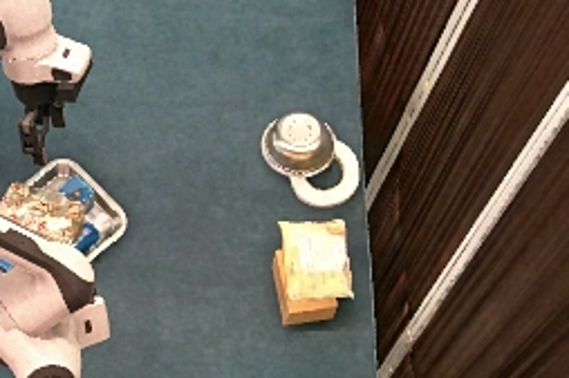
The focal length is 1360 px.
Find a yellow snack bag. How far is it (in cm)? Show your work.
Position in the image: (314, 244)
Opposite edges: (311, 221), (320, 297)
Span in the image = sqrt((320 - 311)^2 + (297 - 221)^2) = 77 px
Real span: about 13.3 cm
Distance = focal length * real span / span in the image = 1360 * 13.3 / 77 = 234.9 cm
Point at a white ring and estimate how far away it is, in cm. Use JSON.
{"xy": [316, 195], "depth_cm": 234.4}
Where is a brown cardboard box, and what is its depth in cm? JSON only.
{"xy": [299, 309], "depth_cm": 221.5}
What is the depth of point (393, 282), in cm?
250.1
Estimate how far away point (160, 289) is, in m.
2.28
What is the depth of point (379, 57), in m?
2.64
